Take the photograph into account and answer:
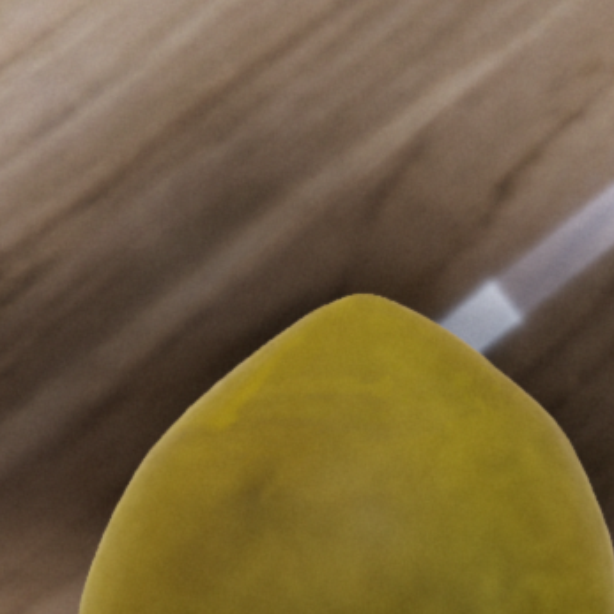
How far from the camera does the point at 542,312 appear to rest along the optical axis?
0.318ft

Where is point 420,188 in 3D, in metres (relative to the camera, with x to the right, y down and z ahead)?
(0.020, -0.020, 0.099)

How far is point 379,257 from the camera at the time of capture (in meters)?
0.101

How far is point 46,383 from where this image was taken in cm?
11.3

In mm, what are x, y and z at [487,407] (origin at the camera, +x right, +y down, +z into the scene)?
(19, 10, 60)

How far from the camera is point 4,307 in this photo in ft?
0.370

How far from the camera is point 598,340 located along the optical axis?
9.6 cm

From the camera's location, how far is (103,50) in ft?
0.348

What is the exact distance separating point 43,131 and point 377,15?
0.058 meters

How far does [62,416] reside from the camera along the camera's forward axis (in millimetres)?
113

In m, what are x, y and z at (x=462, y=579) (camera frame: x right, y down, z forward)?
(0.013, 0.021, 0.050)

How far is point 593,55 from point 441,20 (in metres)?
0.027

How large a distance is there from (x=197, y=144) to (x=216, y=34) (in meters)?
0.019

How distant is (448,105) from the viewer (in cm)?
9.7

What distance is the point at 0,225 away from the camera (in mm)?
112
